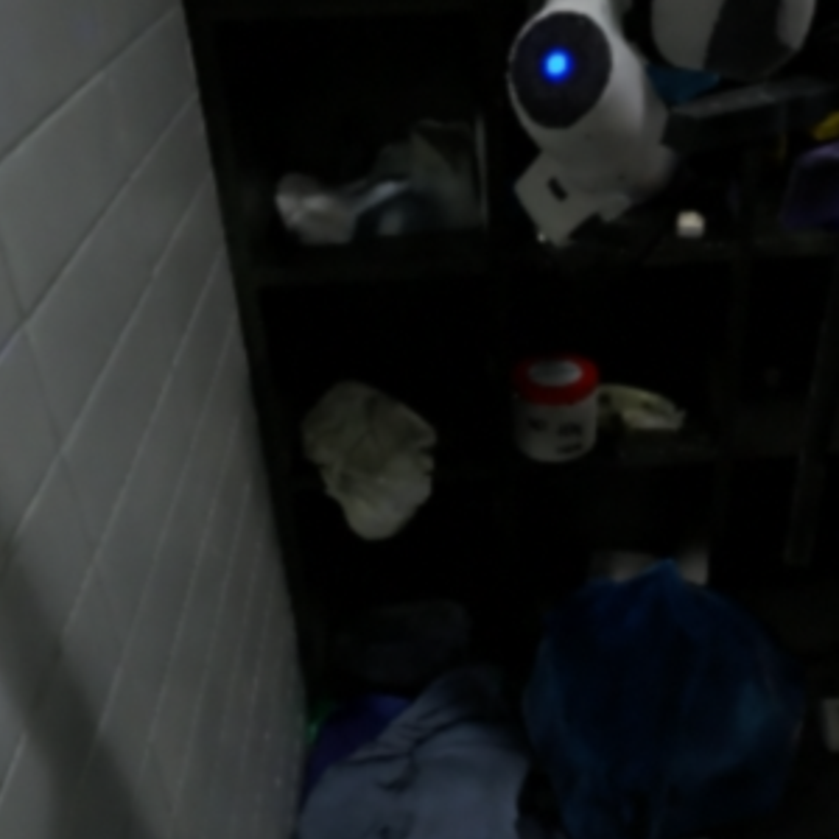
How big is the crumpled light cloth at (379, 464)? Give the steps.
Real size ≈ 16.3 cm
Edges: (317, 402), (419, 504)
Size in the image = √((419 - 317)² + (504 - 402)²) = 144 px
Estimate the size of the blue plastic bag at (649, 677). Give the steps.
Real size ≈ 30.0 cm
Edges: (600, 579), (723, 824)
Size in the image = √((723 - 600)² + (824 - 579)²) = 274 px
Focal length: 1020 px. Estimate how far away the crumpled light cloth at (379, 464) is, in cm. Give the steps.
Depth = focal length × real size / size in the image = 1020 × 16.3 / 144 = 115.5 cm
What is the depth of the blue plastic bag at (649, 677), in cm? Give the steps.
Depth = focal length × real size / size in the image = 1020 × 30.0 / 274 = 111.7 cm
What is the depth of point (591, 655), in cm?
112.9
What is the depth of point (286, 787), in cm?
111.3
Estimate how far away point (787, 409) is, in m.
1.23
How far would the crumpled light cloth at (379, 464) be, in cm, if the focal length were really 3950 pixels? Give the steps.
Depth = focal length × real size / size in the image = 3950 × 16.3 / 144 = 447.1 cm
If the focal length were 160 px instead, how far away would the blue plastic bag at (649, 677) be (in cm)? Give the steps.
Depth = focal length × real size / size in the image = 160 × 30.0 / 274 = 17.5 cm
